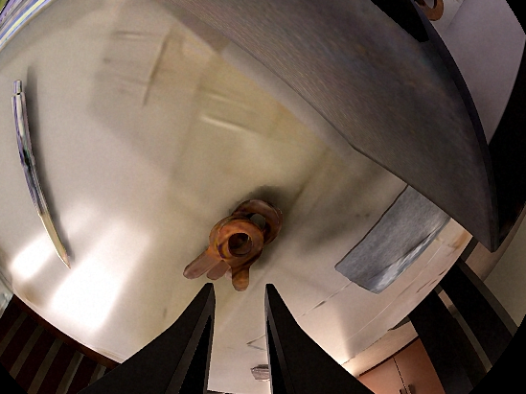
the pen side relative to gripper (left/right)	Left
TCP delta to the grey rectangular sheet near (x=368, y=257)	0.07 m to the right, 0.00 m up and 0.01 m forward
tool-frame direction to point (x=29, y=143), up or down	Up
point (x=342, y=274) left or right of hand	Right
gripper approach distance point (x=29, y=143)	0.01 m
